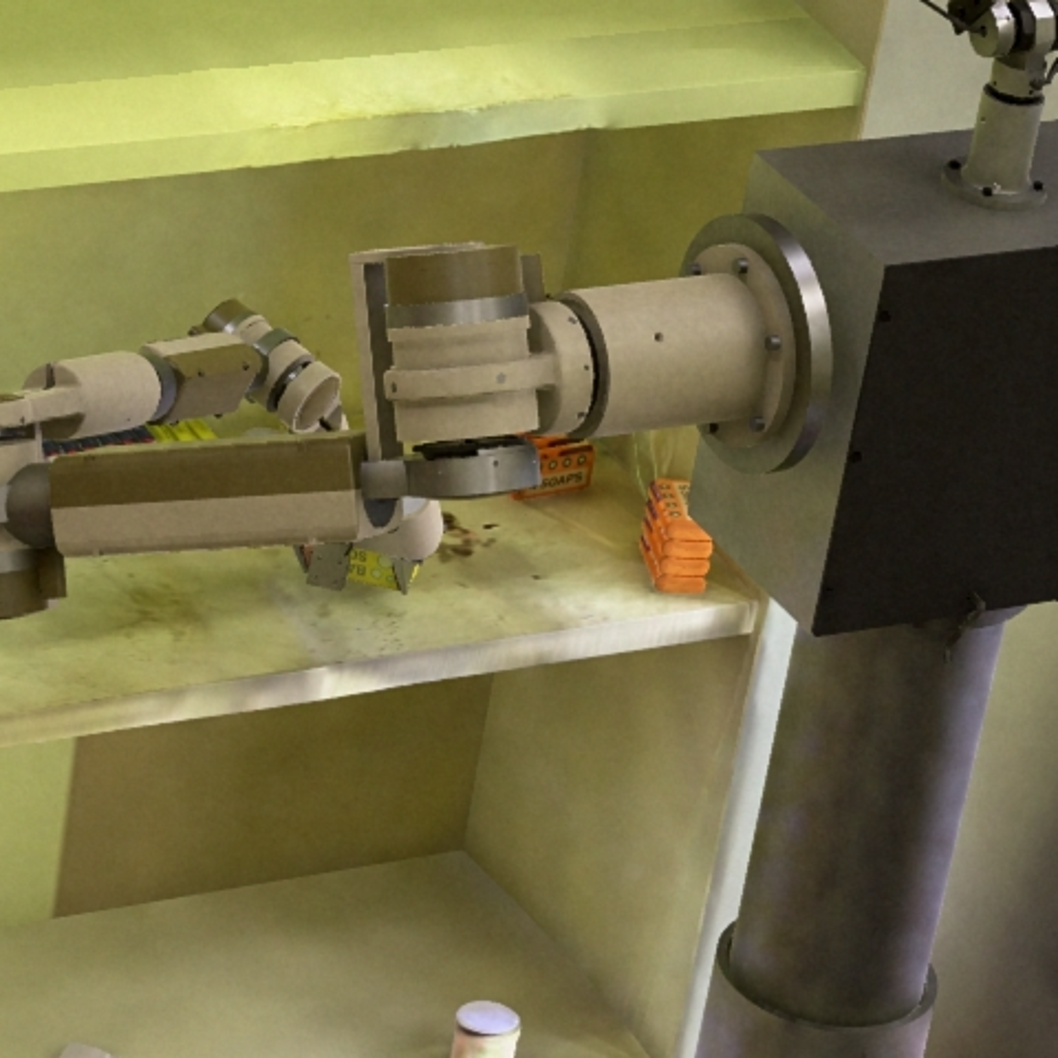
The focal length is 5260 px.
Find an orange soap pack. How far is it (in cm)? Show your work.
Position in the image: (666, 541)
Edges: (675, 480), (675, 592)
Span in the image = 592 - 480 = 112 px
Actual span ≈ 9.0 cm
Distance = focal length × actual span / span in the image = 5260 × 9.0 / 112 = 422.7 cm
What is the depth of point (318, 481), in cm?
326.1
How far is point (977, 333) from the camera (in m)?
3.315
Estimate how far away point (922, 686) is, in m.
3.480
